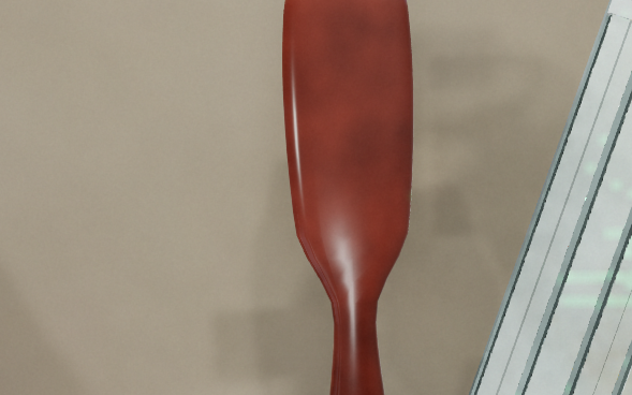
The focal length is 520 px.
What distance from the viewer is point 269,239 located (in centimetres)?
21.6

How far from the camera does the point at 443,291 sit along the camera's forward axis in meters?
0.21

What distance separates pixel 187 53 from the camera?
0.711ft

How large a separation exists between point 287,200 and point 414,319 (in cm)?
7.1

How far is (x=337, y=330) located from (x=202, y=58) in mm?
131

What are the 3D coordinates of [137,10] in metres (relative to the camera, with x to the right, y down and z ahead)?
(-0.072, -0.076, 0.218)

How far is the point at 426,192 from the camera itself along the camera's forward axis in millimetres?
210

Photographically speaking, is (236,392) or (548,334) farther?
(548,334)

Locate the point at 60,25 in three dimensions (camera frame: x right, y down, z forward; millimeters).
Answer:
(-103, -70, 221)

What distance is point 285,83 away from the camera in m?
0.14

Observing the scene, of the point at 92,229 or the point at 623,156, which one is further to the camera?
the point at 623,156

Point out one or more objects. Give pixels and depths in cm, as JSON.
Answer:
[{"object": "red shoe brush", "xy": [342, 84], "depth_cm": 13.5}]

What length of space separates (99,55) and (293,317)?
0.13 metres

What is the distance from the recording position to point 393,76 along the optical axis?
13.5cm

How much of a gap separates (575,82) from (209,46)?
148mm

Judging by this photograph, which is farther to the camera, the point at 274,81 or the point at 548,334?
the point at 548,334

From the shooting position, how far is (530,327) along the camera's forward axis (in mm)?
337

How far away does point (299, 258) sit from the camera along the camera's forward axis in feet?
0.70
